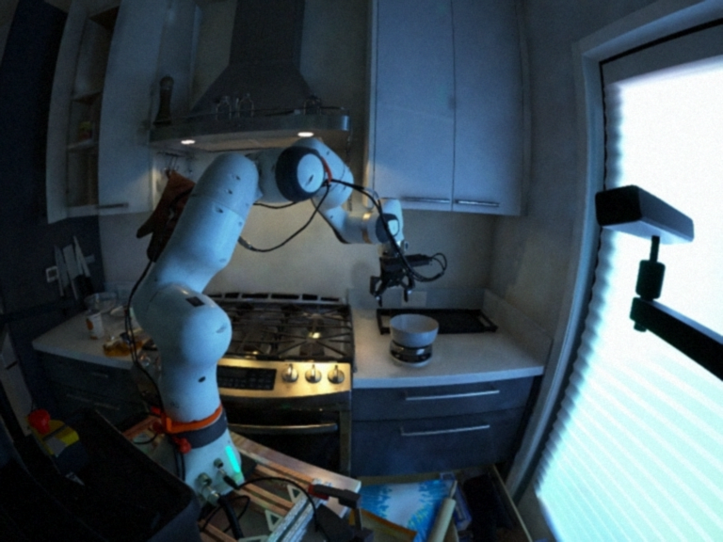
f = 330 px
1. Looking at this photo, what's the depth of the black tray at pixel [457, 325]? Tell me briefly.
Maybe 136.8 cm.
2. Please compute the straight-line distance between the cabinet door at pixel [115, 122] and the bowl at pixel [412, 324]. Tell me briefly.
152.8 cm or so.
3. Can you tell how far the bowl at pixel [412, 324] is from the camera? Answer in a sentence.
I'd estimate 123.8 cm.
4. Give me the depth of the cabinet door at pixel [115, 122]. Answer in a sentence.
The cabinet door at pixel [115, 122] sits about 102.4 cm away.
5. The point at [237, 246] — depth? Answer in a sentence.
The depth is 151.3 cm.
